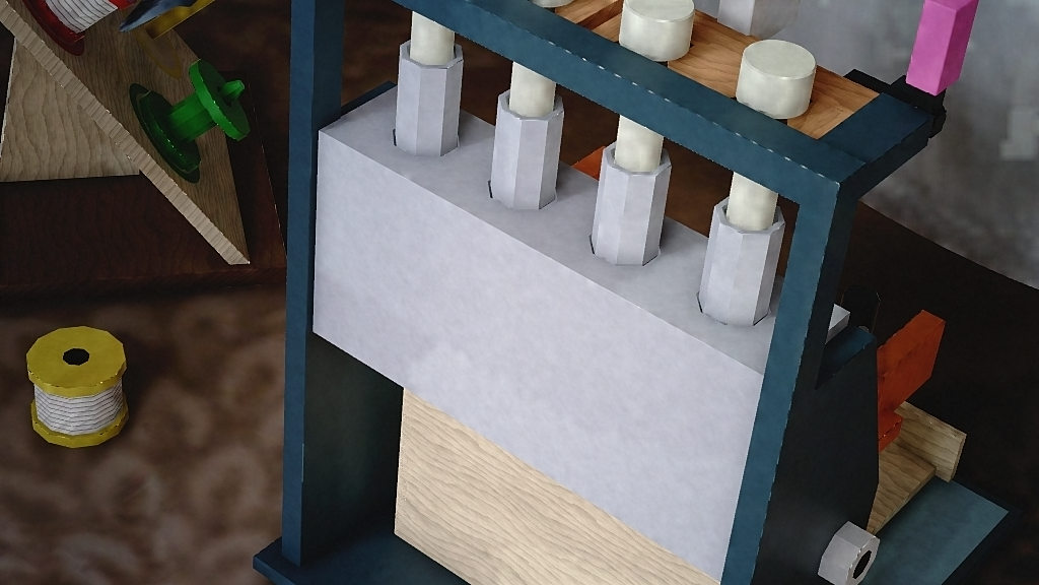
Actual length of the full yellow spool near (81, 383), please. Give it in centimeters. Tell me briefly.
It measures roughly 5.9 centimeters.

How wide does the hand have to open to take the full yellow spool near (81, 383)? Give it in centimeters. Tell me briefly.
4.1 centimeters, roughly.

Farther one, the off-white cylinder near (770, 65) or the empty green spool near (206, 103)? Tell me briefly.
I think the empty green spool.

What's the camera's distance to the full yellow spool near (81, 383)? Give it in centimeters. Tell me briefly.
The camera is 95.8 centimeters from the full yellow spool near (81, 383).

